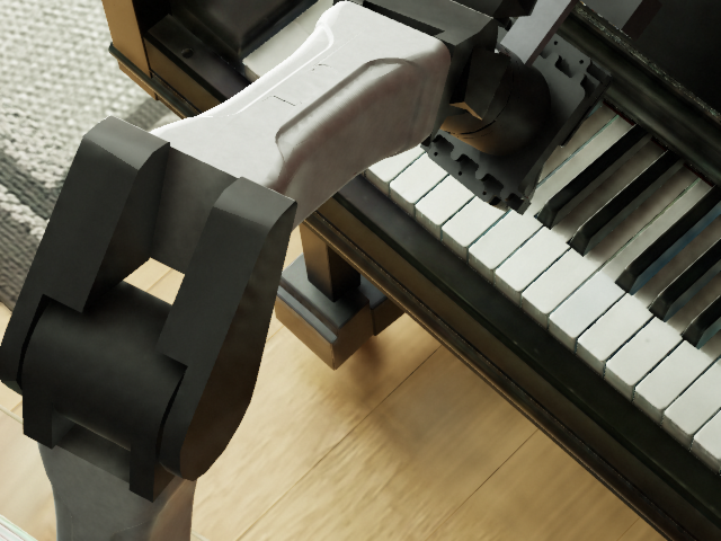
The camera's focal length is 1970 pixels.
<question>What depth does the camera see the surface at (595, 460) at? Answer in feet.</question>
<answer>4.2 feet</answer>
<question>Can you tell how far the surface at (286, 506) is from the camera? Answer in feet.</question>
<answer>6.5 feet</answer>
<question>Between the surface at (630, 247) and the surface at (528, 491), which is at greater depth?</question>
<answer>The surface at (528, 491)</answer>
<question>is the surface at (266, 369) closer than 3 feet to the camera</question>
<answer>No</answer>
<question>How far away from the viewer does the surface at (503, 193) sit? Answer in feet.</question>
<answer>3.7 feet</answer>
